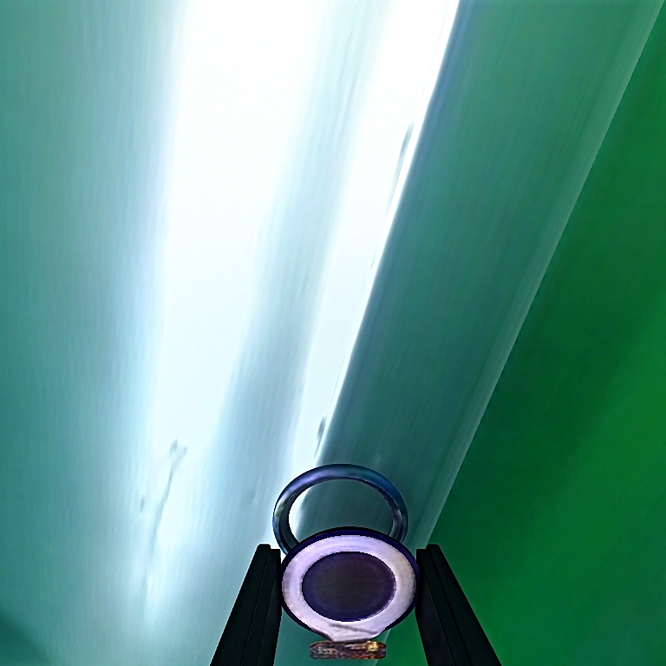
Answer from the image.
1. For the log: distance between the white rimmed disc at (377, 577) and the blue-grey ring at (297, 486)?
The blue-grey ring at (297, 486) lies at a distance from the white rimmed disc at (377, 577) of about 3.7 cm.
2. Is the surface at (532, 661) or the surface at (350, 592) the nearer one?
Between the surface at (532, 661) and the surface at (350, 592), the lens is nearest to the surface at (350, 592).
3. Is distance camera to the white rimmed disc at (377, 577) smaller than 20 cm?
Yes
4. Please estimate how far the surface at (350, 592) lies from the surface at (532, 661).
The real-world distance between the surface at (350, 592) and the surface at (532, 661) is approximately 14.7 cm.
